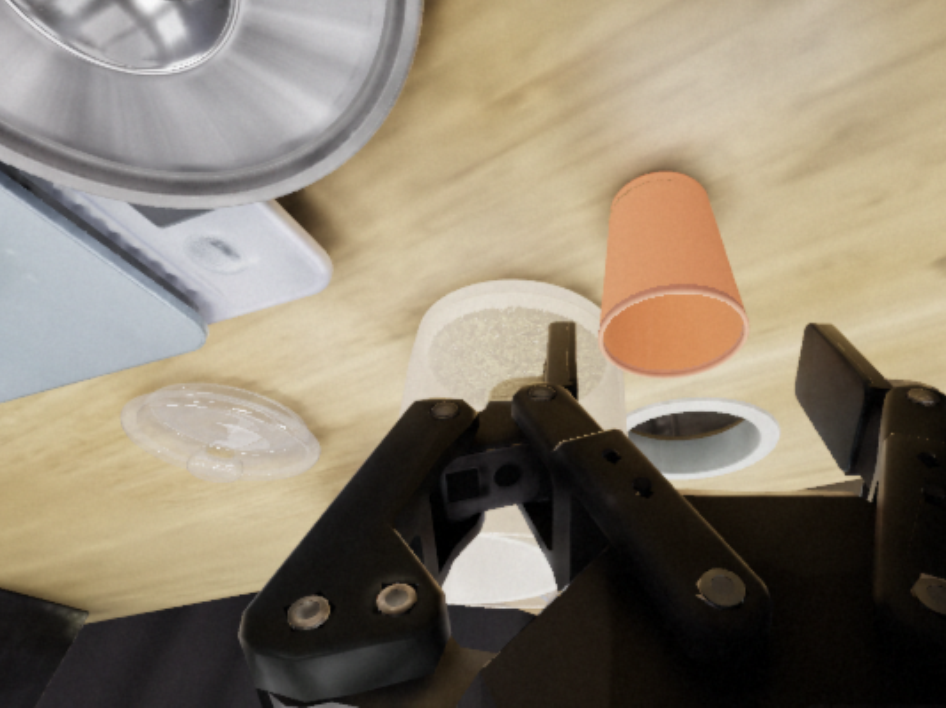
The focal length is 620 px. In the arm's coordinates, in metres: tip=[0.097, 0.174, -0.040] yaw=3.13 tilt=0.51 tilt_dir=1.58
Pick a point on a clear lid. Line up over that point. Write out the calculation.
Clear lid: pixel (196, 426)
Where the gripper would land: (667, 230)
Error right in the image ≈ -0.209 m
Error up in the image ≈ -0.119 m
Image right, in the arm's axes = (cos(yaw), sin(yaw)) = (cos(3.13), sin(3.13)) = (-1.000, 0.012)
Image up, in the arm's axes = (-sin(yaw), cos(yaw)) = (-0.012, -1.000)
Move = error right × image right + error up × image up = -0.209 × (-1.000, 0.012) + (-0.119) × (-0.012, -1.000) = (0.210, 0.116) m
New position = tip + move = (0.097, 0.174) + (0.210, 0.116) = (0.307, 0.290) m
Length of the move = √(0.210² + 0.116²) = 0.240 m
Lined up before the move (within 0.02 m)? 0.240 ≥ 0.02, so no
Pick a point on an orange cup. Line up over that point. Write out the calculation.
Orange cup: pixel (652, 316)
Where the gripper would land: (667, 230)
Error right in the image ≈ -0.005 m
Error up in the image ≈ -0.016 m
Image right, in the arm's axes = (cos(yaw), sin(yaw)) = (cos(3.13), sin(3.13)) = (-1.000, 0.012)
Image up, in the arm's axes = (-sin(yaw), cos(yaw)) = (-0.012, -1.000)
Move = error right × image right + error up × image up = -0.005 × (-1.000, 0.012) + (-0.016) × (-0.012, -1.000) = (0.005, 0.016) m
New position = tip + move = (0.097, 0.174) + (0.005, 0.016) = (0.102, 0.190) m
Length of the move = √(0.005² + 0.016²) = 0.017 m
Lined up before the move (within 0.02 m)? 0.017 < 0.02, so yes
